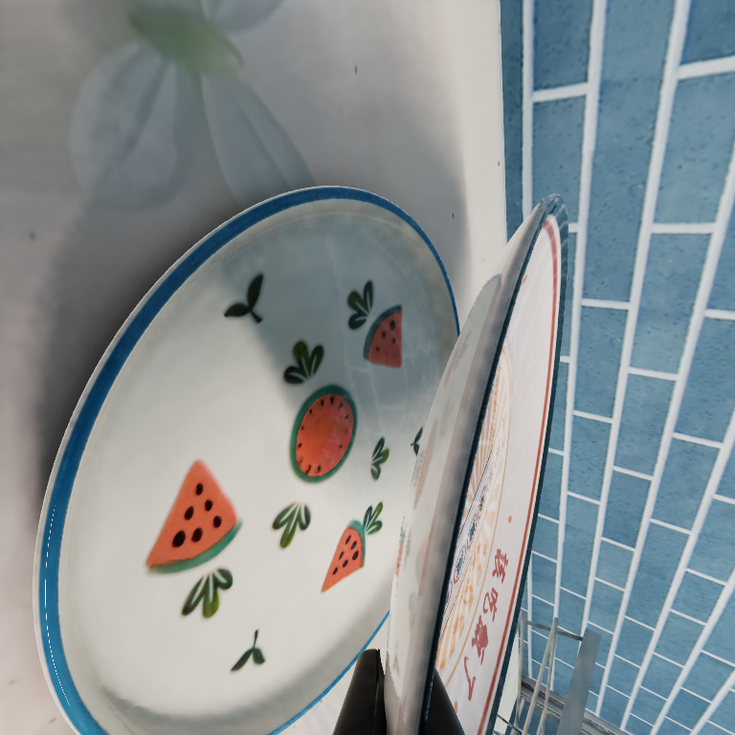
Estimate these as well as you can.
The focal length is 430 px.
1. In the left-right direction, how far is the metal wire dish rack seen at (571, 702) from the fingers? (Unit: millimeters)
140 right
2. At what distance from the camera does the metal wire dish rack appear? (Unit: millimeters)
319
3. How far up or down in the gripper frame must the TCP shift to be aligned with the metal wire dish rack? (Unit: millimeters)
252 down
